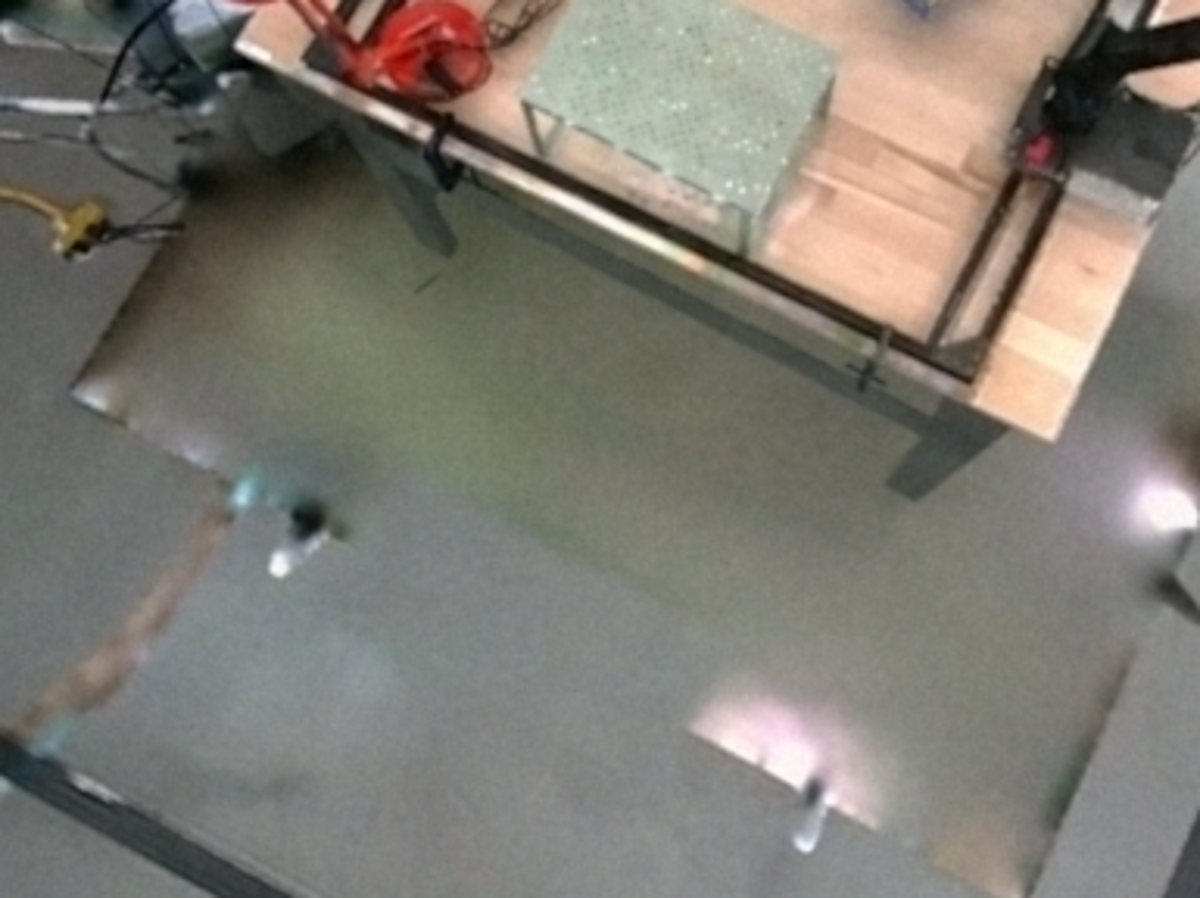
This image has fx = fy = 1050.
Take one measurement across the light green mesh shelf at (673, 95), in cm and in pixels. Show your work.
Real size ≈ 35.9 cm
Edges: (551, 36), (803, 159)
Size in the image = √((803 - 551)² + (159 - 36)²) = 280 px
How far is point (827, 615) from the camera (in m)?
2.112
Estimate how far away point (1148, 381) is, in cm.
216.8
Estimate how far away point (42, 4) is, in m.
2.403
